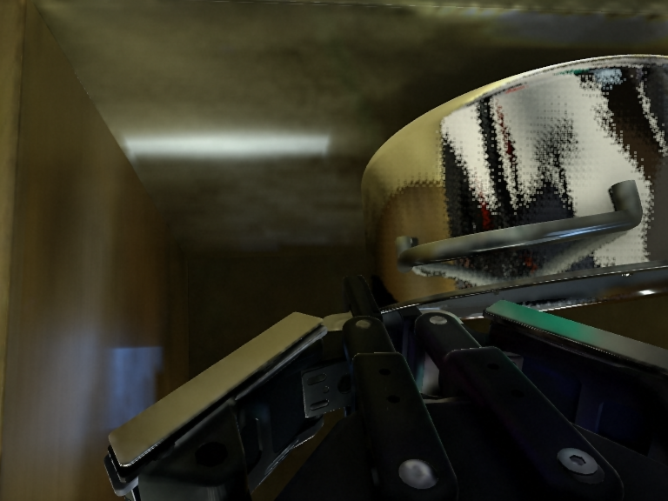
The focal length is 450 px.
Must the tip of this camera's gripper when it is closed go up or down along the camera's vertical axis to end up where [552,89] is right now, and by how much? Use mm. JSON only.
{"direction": "up", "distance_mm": 59}

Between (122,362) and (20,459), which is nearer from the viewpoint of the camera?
(20,459)

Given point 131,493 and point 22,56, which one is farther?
point 22,56

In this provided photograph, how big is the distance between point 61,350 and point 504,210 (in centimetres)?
12.5

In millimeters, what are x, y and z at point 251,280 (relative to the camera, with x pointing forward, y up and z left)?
(480, -32, 89)

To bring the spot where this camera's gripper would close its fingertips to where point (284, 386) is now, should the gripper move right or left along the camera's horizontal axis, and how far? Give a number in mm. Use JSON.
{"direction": "left", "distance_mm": 25}

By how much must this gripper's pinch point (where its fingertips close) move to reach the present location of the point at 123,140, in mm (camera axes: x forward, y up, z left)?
(15, 66, 104)

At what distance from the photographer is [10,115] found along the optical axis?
0.325 feet

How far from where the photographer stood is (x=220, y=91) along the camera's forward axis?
0.160 m

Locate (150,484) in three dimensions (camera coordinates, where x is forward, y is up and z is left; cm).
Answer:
(7.4, -4.0, 3.1)

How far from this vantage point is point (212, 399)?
0.287ft

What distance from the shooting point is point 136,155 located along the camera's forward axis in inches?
8.05

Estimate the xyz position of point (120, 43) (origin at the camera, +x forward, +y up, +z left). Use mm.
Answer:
(128, 61, 63)

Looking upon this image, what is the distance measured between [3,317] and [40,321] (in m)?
0.017

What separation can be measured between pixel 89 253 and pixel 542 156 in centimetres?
14.0

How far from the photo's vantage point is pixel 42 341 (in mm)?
108

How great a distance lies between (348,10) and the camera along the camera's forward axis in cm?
12.7

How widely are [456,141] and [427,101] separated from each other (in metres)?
0.060

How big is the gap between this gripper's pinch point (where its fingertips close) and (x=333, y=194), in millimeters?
129

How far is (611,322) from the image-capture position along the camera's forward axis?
27.2 centimetres

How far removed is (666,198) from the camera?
0.111 meters

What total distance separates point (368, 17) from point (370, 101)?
0.048 metres

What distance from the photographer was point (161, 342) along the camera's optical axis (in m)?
0.287

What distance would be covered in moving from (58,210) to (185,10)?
65 mm

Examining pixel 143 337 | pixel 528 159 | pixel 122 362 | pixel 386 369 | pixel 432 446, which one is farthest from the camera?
pixel 143 337

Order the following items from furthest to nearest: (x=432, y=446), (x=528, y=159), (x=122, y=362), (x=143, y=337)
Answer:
(x=143, y=337) > (x=122, y=362) > (x=528, y=159) > (x=432, y=446)

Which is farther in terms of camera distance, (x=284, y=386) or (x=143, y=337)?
(x=143, y=337)
